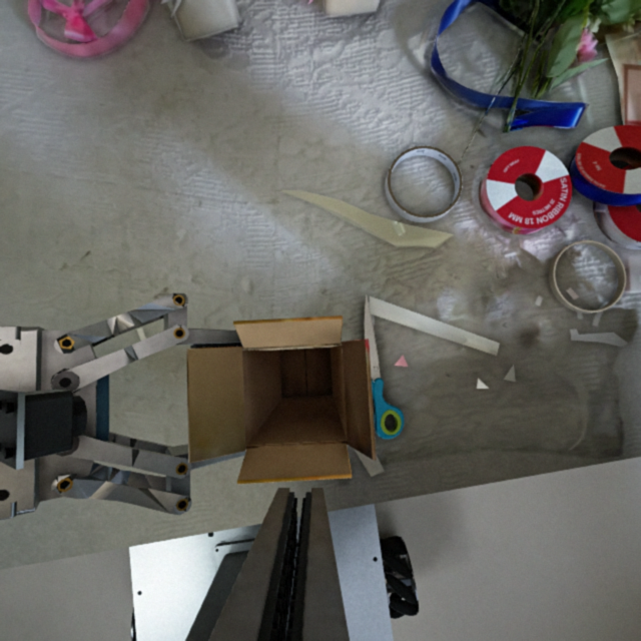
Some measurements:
What's the camera's distance to the brown cardboard box at x=300, y=405? Answer: About 12.0 in.
How far is it from the loose blue ribbon at x=459, y=91 over to the brown cardboard box at x=300, y=405? Answer: About 15.0 in.
For this image, determine the depth of the white tape roll at x=402, y=156. Answer: About 14.8 in.
Estimate the distance between the camera and the loose blue ribbon at x=459, y=91. Answer: About 15.0 in.
What's the z-distance of the pink ribbon at x=82, y=30 from the camera? Answer: About 15.2 in.
Now find how far the thin beige ring at x=600, y=245 is from the spot at pixel x=307, y=267. Answer: About 12.7 in.
